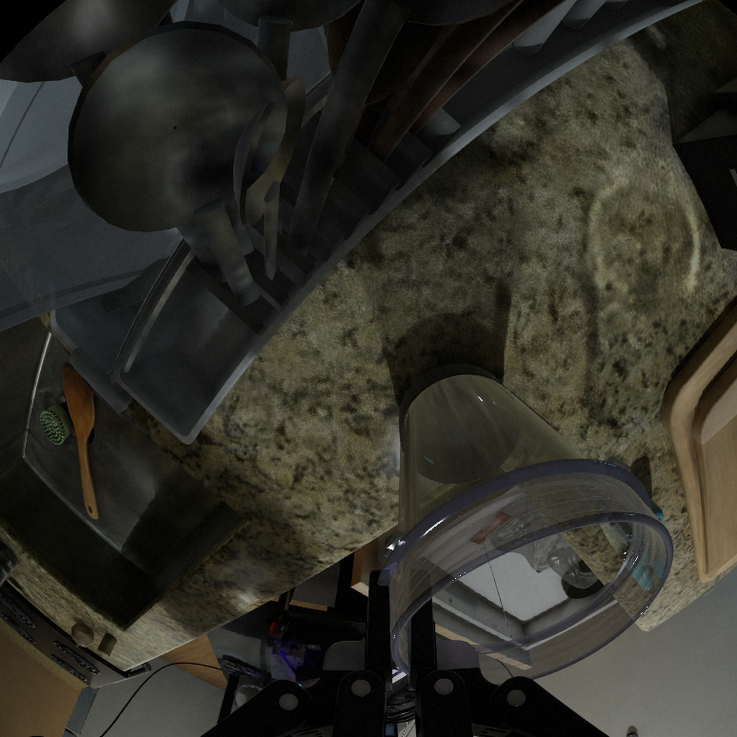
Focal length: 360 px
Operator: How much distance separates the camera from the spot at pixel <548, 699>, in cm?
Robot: 5.2 centimeters
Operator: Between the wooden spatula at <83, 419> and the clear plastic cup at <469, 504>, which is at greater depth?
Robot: The wooden spatula
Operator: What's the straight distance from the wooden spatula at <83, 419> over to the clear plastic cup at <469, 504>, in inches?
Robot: 23.9 inches
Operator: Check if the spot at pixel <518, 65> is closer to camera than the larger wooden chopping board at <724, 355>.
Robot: Yes
